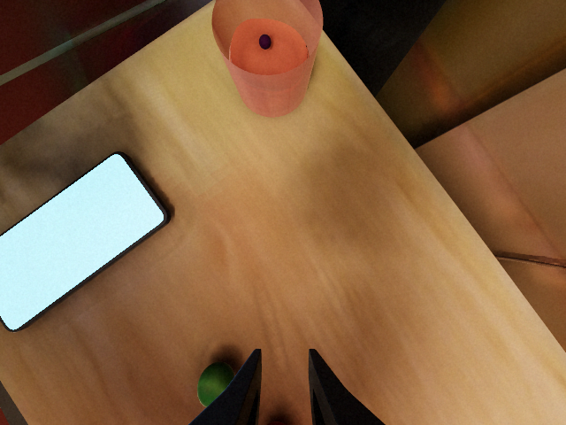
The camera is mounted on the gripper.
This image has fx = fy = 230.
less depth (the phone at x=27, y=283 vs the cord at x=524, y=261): The phone.
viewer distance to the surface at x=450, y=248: 19.3 centimetres.
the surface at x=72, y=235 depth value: 18.5 centimetres.
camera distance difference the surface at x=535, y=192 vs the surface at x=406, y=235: 14.2 centimetres.
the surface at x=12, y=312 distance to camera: 18.3 centimetres.
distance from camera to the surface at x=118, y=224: 18.5 centimetres.
